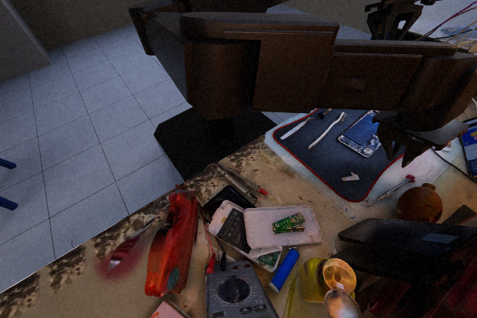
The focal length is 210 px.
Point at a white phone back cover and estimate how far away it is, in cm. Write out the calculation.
Pixel: (263, 229)
Edges: (245, 228), (317, 222)
Size in pixels = sqrt((317 - 245)^2 + (228 - 222)^2) = 72 px
Real size: about 13.7 cm
Distance = focal length * real size / size in pixels = 210 * 13.7 / 72 = 40.0 cm
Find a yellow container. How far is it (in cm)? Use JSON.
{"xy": [334, 285], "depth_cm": 25.0}
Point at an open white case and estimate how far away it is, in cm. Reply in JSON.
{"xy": [233, 227], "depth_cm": 38.0}
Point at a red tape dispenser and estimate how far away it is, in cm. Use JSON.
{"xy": [169, 273], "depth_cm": 29.0}
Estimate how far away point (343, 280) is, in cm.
25.3
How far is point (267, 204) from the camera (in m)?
0.42
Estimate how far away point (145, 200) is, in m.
1.23
